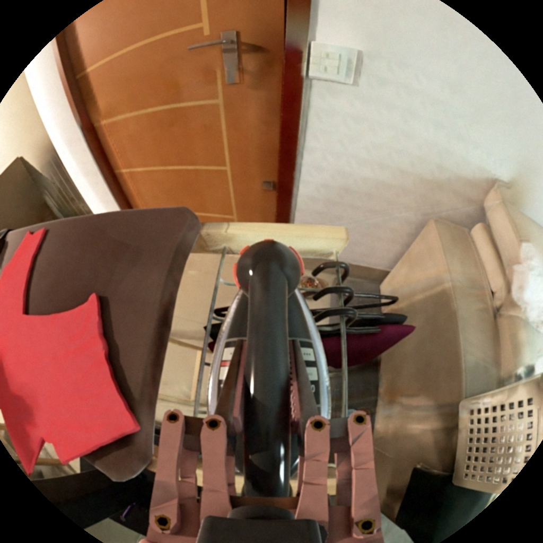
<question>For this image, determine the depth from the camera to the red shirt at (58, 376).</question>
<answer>15.2 cm.</answer>
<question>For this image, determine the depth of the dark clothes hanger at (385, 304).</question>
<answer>44.1 cm.</answer>
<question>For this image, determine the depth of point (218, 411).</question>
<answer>8.4 cm.</answer>
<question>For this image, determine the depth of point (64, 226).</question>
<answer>29.2 cm.</answer>
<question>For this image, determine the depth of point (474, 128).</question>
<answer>40.3 cm.</answer>
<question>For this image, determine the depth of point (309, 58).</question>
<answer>41.4 cm.</answer>
